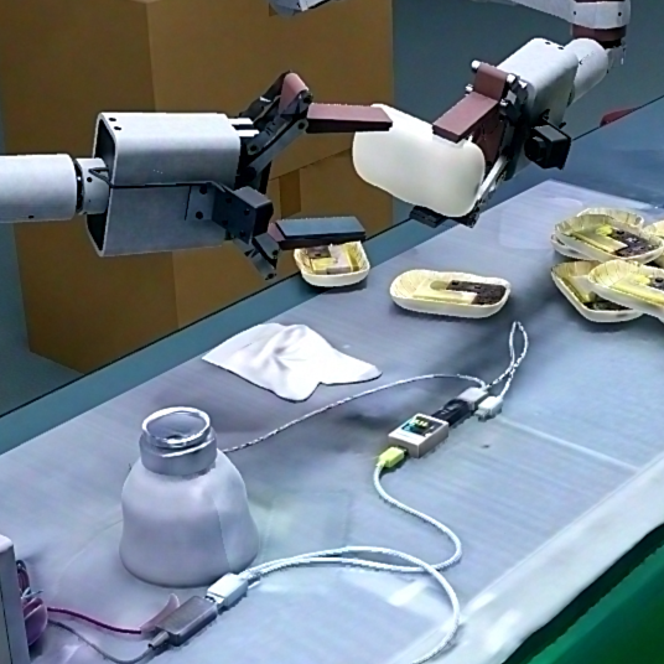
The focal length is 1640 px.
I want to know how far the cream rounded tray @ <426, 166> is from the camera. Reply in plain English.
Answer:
Approximately 110.8 cm.
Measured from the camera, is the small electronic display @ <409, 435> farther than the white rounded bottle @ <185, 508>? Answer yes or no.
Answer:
yes
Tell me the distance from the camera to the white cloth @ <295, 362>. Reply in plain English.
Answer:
127.3 cm or so.
